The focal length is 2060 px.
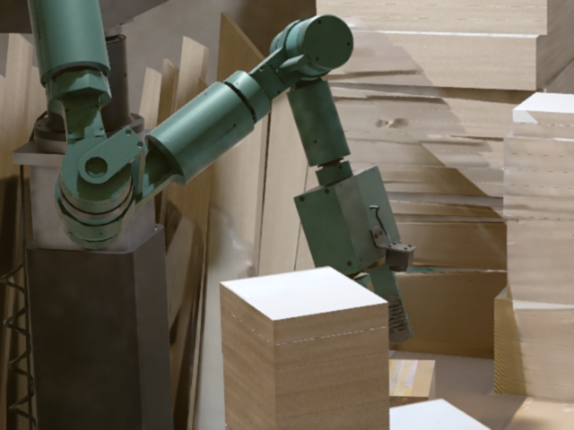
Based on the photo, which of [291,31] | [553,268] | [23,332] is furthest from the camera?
[23,332]

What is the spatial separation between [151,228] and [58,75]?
66.7 cm

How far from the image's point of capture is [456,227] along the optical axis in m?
2.72

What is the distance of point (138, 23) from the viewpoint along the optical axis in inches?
141.12

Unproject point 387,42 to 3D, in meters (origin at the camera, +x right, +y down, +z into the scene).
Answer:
(0.130, -0.224, 2.666)

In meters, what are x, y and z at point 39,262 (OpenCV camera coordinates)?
(-0.301, 0.057, 2.499)

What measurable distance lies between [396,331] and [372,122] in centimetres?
65.6

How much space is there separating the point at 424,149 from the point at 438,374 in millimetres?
305

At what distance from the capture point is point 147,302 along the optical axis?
253.3cm

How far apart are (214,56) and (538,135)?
121.2 cm

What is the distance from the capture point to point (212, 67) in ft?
11.71

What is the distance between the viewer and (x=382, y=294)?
2.10 metres

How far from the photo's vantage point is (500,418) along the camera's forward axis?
2443 mm

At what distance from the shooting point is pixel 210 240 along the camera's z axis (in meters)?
3.29

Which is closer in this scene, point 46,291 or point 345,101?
point 46,291

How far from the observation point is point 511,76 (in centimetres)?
262.1

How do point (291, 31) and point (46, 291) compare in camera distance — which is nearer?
point (291, 31)
